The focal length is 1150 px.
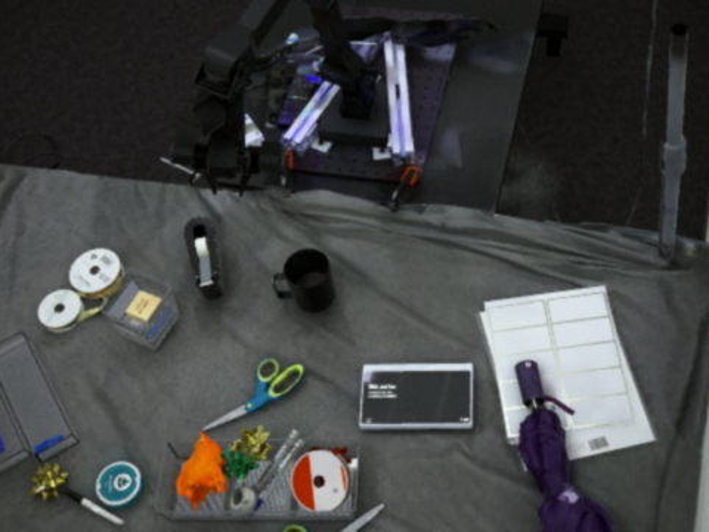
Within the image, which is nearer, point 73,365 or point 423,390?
point 423,390

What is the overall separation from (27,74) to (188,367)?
6.031 ft

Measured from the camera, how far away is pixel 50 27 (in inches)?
145.02

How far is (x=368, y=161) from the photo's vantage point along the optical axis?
225.9cm

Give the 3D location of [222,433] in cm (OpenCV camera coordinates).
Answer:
(-22.9, 29.1, 199.2)

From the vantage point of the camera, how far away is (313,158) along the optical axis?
7.487ft

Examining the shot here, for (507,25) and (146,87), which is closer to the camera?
(507,25)

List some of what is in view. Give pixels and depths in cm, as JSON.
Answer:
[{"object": "red ribbon spool", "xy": [331, 488], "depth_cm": 184.1}, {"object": "black tape dispenser", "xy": [206, 271], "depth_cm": 211.6}, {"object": "purple umbrella", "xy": [563, 503], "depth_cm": 177.3}, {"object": "white label sheets", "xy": [564, 348], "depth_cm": 198.5}, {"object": "clear containers", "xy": [27, 384], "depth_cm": 209.4}]

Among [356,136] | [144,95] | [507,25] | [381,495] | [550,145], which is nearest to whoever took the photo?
[381,495]

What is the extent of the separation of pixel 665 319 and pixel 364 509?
2.033ft

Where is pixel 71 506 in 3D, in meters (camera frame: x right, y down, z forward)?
(-0.481, 0.408, 1.956)

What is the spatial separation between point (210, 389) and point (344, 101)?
0.62m

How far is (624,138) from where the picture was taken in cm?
312.5

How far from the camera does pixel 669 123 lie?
1.75 m

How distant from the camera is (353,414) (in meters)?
1.98

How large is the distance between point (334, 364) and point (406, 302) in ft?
0.58

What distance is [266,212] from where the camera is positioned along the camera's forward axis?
2.24 meters

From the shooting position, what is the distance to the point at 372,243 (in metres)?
2.17
